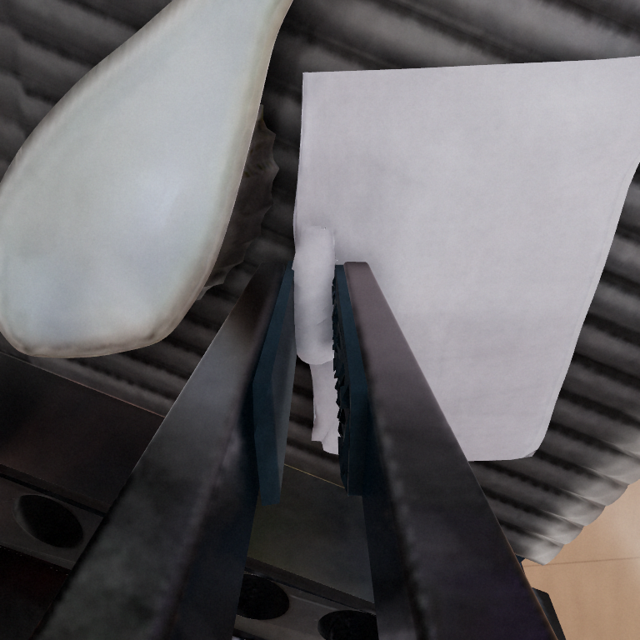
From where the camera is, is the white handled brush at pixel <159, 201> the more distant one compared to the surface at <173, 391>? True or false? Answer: False
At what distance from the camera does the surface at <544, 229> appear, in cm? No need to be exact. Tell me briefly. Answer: 8 cm.
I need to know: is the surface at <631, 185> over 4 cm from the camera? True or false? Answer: True
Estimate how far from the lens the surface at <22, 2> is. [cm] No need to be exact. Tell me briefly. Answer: I'd estimate 8 cm.
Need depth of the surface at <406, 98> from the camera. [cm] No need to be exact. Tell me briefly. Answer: It's roughly 8 cm from the lens.
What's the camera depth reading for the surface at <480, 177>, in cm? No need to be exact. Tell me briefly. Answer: Somewhere near 8 cm.
